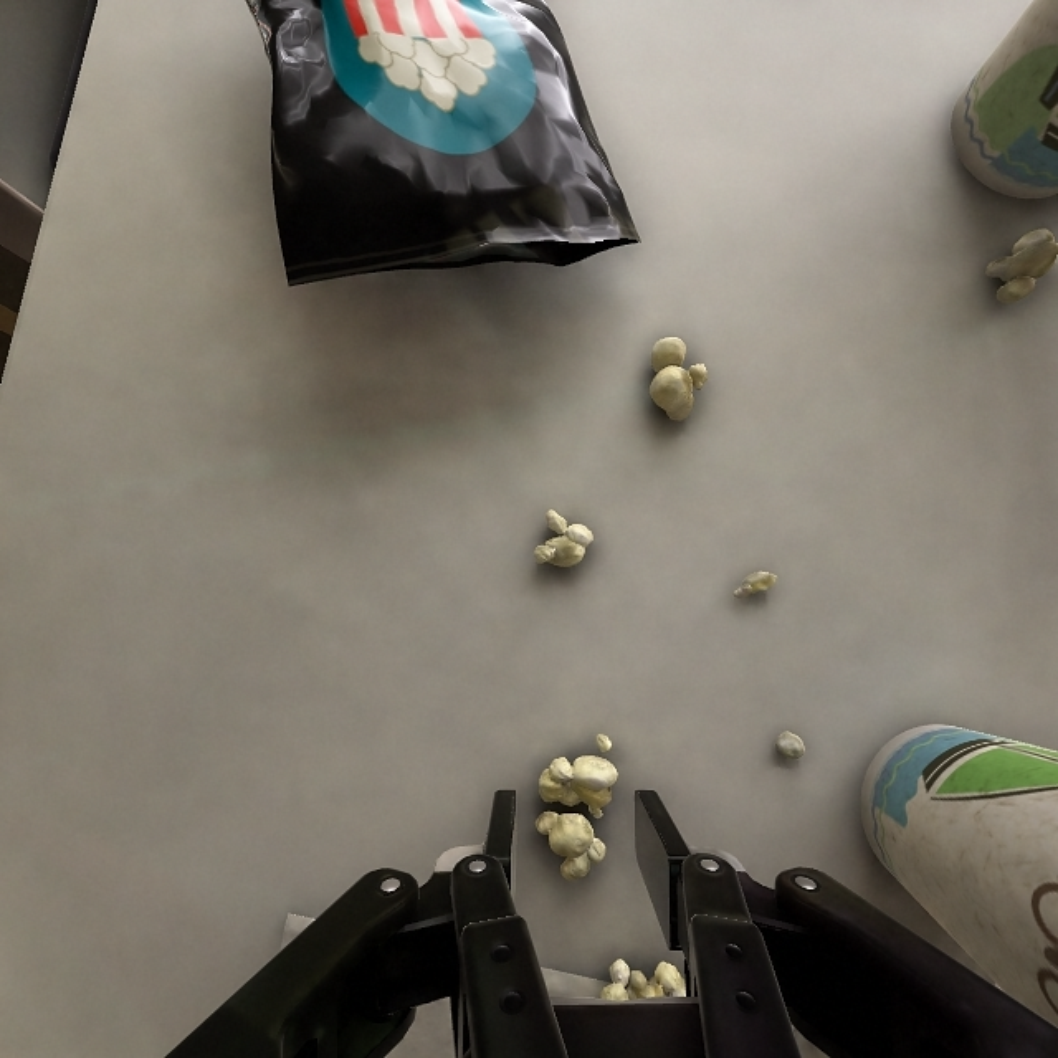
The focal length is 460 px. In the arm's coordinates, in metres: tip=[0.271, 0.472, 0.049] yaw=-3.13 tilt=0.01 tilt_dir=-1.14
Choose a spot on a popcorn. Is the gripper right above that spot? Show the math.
Popcorn: pixel (673, 389)
Going straight down, the gripper lands at: (571, 802)
Offset right in the image ~ 0.037 m
Offset up in the image ~ 0.145 m
Image right, in the arm's axes = (cos(yaw), sin(yaw)) = (cos(-3.13), sin(-3.13)) = (-1.000, -0.012)
Image up, in the arm's axes = (-sin(yaw), cos(yaw)) = (0.012, -1.000)
Move = offset right * image right + offset up * image up = 0.037 * (-1.000, -0.012) + 0.145 * (0.012, -1.000) = (-0.035, -0.145) m
New position = tip + move = (0.271, 0.472) + (-0.035, -0.145) = (0.236, 0.327) m
Distance to move = sqrt((-0.035)**2 + (-0.145)**2) = 0.149 m
Lined up (within 0.02 m)? 0.149 >= 0.02, so no
